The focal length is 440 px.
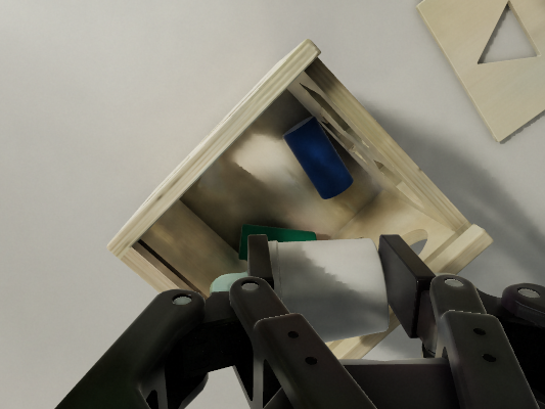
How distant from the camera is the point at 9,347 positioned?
0.37 metres

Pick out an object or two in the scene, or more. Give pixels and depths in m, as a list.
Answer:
- blue cylinder (318,156): 0.320 m
- wooden sorter lid board (530,81): 0.351 m

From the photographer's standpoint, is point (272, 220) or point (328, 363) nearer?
point (328, 363)

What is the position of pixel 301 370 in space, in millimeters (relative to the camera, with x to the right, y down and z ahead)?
(5, 32, 83)

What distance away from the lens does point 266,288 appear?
12.0 centimetres

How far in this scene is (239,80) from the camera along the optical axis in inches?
13.24

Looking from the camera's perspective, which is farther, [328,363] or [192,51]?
[192,51]

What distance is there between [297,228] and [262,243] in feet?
0.68

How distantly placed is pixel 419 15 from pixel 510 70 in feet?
0.27

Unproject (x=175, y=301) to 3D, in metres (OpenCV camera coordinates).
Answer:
(-0.026, 0.025, 0.114)

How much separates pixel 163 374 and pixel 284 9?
296 mm

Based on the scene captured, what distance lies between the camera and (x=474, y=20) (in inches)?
13.26

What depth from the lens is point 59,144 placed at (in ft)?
1.10

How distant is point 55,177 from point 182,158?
0.10 metres

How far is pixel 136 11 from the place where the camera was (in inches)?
12.56

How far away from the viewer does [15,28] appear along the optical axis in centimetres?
31.4

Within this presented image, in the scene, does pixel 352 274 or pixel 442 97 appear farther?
pixel 442 97

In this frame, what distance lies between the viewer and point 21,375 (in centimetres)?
37.8
